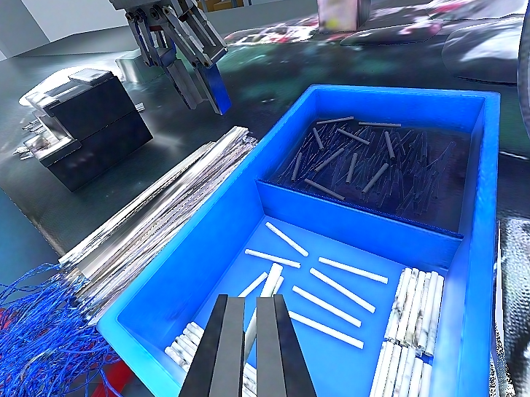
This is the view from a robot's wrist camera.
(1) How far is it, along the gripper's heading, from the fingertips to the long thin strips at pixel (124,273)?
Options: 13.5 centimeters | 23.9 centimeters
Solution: 13.5 centimeters
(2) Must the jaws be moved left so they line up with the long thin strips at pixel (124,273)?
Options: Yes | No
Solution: Yes
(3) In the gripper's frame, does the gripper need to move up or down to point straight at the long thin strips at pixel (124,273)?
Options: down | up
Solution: down
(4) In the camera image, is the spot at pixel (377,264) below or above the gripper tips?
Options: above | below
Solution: above
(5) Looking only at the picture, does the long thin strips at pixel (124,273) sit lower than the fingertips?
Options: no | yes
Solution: no
